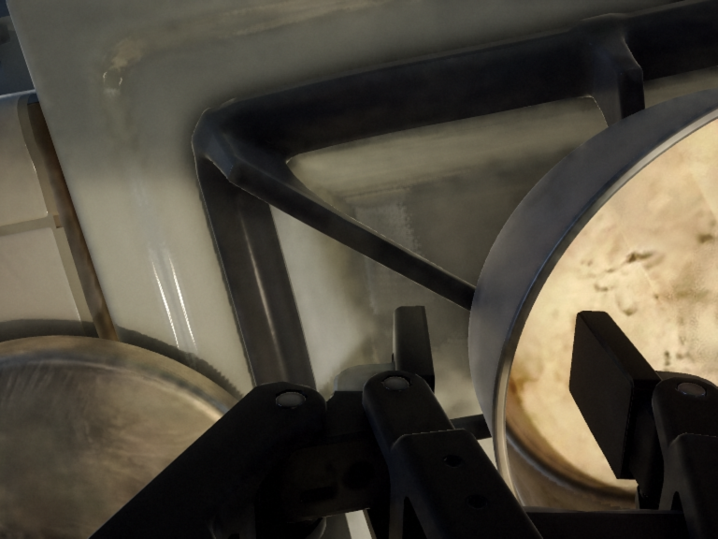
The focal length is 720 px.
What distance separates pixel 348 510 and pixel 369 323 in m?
0.163

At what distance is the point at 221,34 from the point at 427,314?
0.132 metres

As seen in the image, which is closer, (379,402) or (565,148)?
(379,402)

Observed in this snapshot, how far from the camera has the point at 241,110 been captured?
0.224m

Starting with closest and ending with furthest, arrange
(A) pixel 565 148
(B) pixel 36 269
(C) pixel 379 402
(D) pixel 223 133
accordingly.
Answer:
(C) pixel 379 402 → (D) pixel 223 133 → (B) pixel 36 269 → (A) pixel 565 148

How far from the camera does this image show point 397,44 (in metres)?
0.227

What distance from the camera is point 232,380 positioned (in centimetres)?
26.3

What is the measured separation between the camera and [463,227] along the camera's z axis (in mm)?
277

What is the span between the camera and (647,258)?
8.64 inches

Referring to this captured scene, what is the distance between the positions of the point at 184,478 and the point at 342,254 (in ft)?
0.585

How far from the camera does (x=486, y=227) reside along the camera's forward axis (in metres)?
0.277

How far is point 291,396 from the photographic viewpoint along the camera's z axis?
12.1cm

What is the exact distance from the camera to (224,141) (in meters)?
0.217

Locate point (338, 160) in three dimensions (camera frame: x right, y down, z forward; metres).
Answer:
(-0.007, -0.037, 0.245)

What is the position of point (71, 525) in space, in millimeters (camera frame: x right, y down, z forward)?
(-98, 87, 246)

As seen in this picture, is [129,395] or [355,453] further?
[129,395]

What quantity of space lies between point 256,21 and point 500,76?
0.253 feet
